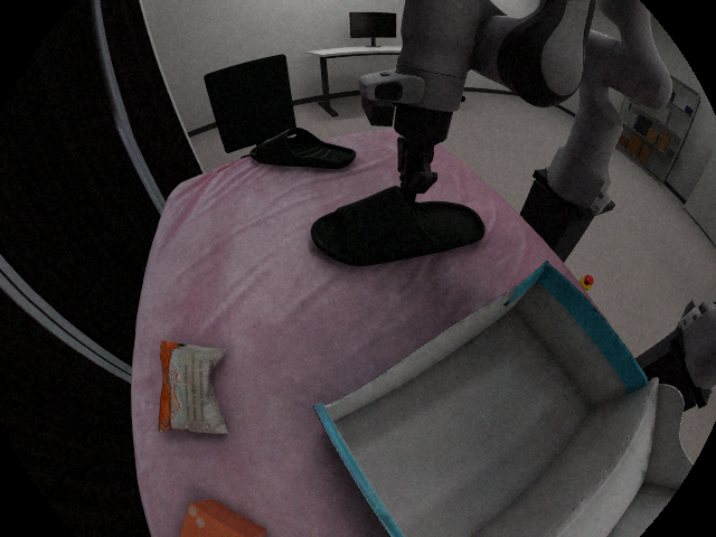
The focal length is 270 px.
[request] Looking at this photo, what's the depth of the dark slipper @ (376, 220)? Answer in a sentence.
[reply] The dark slipper @ (376, 220) has a depth from the camera of 358mm.
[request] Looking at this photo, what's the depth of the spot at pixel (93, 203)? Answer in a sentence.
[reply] The spot at pixel (93, 203) has a depth from the camera of 399mm.
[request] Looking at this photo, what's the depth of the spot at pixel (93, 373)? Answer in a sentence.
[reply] The spot at pixel (93, 373) has a depth from the camera of 359mm.
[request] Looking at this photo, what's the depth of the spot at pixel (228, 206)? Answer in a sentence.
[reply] The spot at pixel (228, 206) has a depth from the camera of 483mm.
